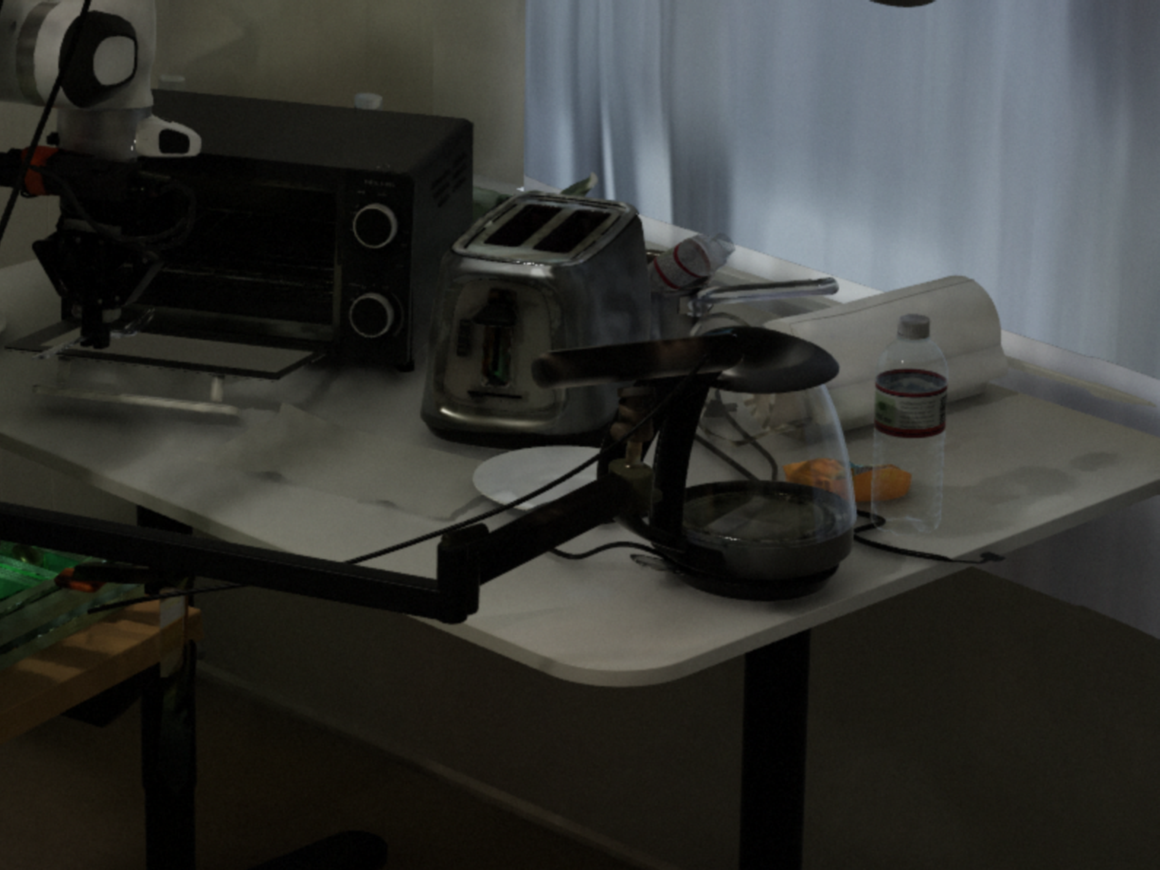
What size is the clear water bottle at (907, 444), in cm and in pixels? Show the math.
Real size ≈ 17.7 cm
Endpoints: (903, 535), (913, 340)
Apparent size = √((913 − 903)² + (535 − 340)²) = 195 px
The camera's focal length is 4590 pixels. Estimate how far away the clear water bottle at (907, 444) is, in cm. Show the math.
Depth = focal length × real size / apparent size = 4590 × 17.7 / 195 = 416.6 cm
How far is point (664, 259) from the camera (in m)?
4.521
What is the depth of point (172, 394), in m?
4.421
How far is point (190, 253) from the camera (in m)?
4.711
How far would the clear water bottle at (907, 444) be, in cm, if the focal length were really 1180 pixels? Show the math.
Depth = focal length × real size / apparent size = 1180 × 17.7 / 195 = 107.1 cm
